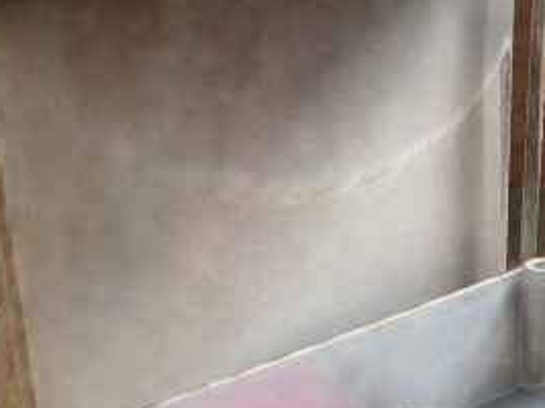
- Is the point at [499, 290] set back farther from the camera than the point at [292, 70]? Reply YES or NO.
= YES
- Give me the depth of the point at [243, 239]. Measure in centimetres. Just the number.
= 16.7
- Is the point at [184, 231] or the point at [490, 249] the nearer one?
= point at [184, 231]
